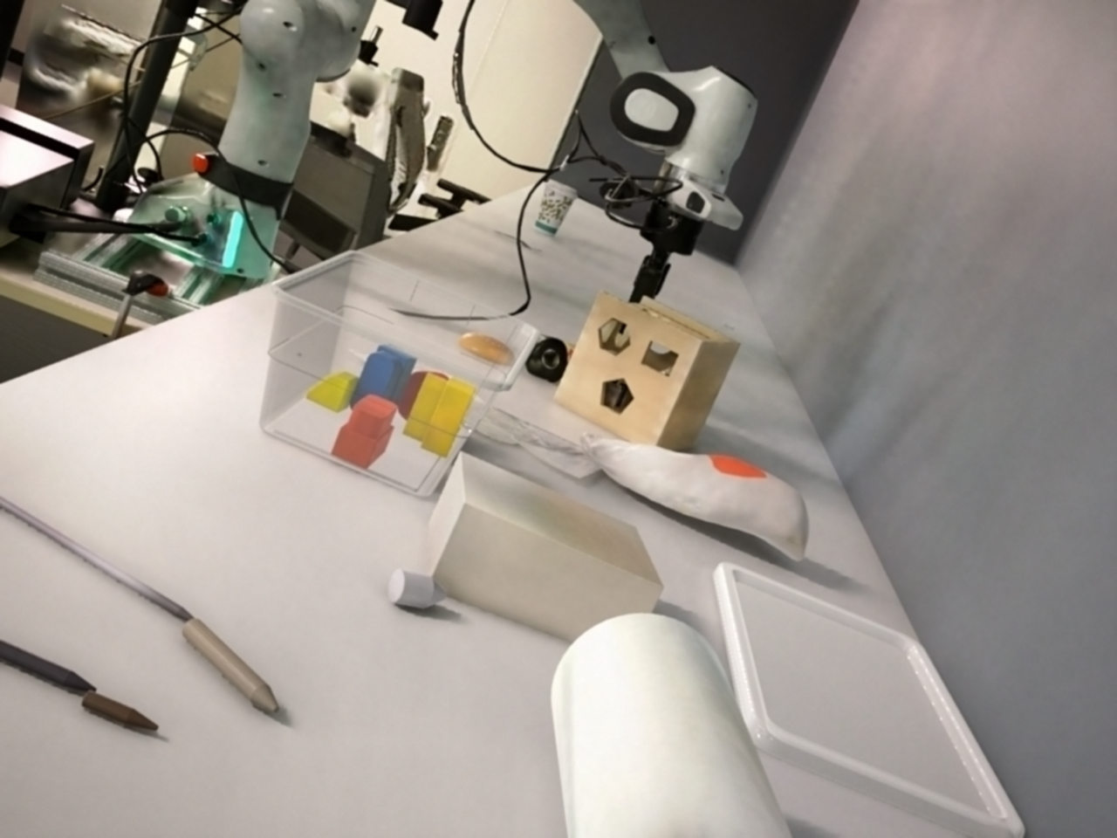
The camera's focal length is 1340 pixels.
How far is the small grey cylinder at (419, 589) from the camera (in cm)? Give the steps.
Physical size ≈ 3.8 cm
Edges: (389, 584), (446, 595)
Apparent size = √((446 - 389)² + (595 - 584)²) = 58 px
Depth = focal length × physical size / apparent size = 1340 × 3.8 / 58 = 87.8 cm
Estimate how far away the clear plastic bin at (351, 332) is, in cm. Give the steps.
Physical size ≈ 17.7 cm
Edges: (272, 324), (484, 415)
Apparent size = √((484 - 272)² + (415 - 324)²) = 231 px
Depth = focal length × physical size / apparent size = 1340 × 17.7 / 231 = 102.7 cm
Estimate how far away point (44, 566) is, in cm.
71.8
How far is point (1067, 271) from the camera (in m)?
1.28
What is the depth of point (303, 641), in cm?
75.7
